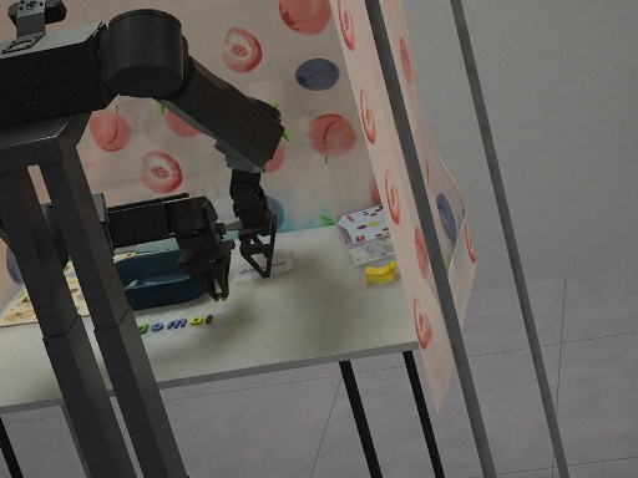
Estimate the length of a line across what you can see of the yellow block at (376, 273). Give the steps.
Real span ~ 5.5 cm
Edge pixels: (366, 276), (394, 270)
Span in the image = sqrt((394 - 366)**2 + (276 - 270)**2) = 29 px
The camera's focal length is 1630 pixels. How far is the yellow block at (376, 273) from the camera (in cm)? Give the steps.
Distance from the camera = focal length * real span / span in the image = 1630 * 5.5 / 29 = 309.1 cm
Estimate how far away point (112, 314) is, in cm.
269.1
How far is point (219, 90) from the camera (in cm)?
276.4
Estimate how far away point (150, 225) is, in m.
2.960
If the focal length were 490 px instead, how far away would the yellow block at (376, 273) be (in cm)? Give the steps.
Distance from the camera = focal length * real span / span in the image = 490 * 5.5 / 29 = 92.9 cm
